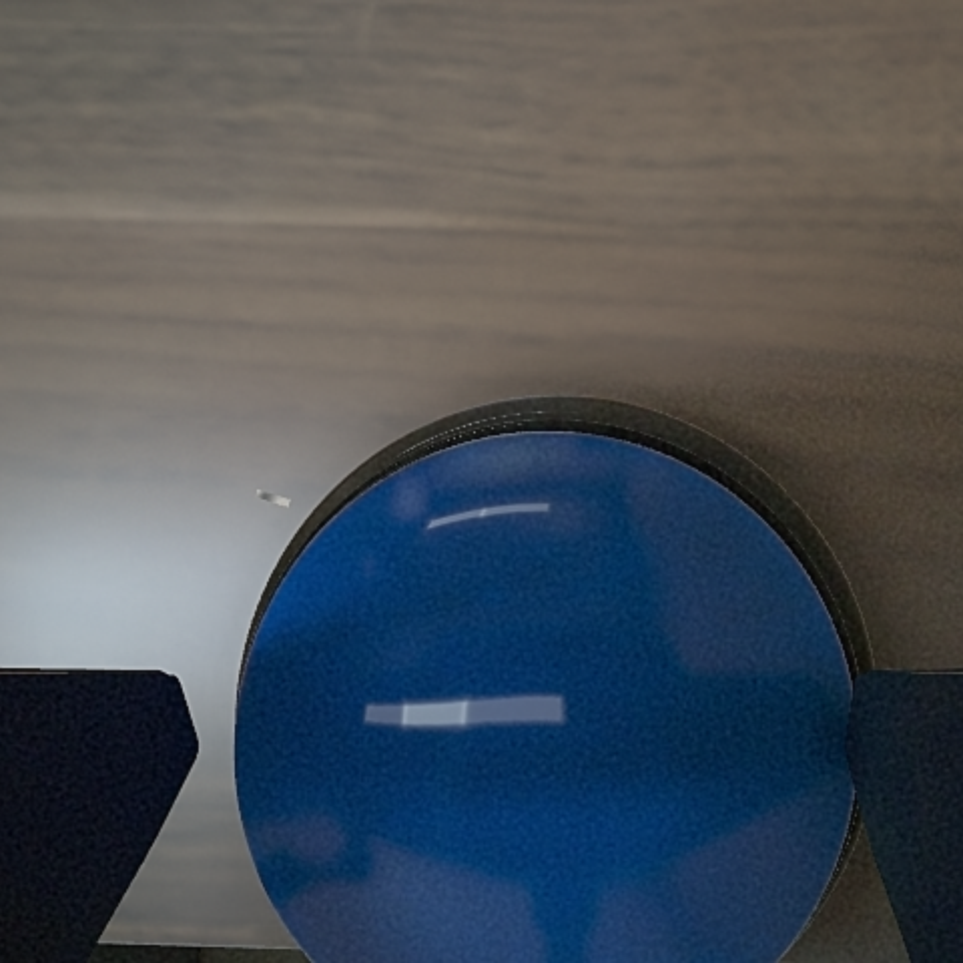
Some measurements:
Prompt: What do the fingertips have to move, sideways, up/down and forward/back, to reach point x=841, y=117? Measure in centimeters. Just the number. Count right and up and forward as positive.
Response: (+4.6, +5.0, +7.8)

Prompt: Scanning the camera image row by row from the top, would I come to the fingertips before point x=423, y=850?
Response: yes

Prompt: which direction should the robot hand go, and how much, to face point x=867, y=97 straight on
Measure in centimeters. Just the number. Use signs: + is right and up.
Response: (+5.0, +5.2)

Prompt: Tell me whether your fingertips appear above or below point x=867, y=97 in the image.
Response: below

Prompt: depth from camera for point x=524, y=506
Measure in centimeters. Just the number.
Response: 10.7

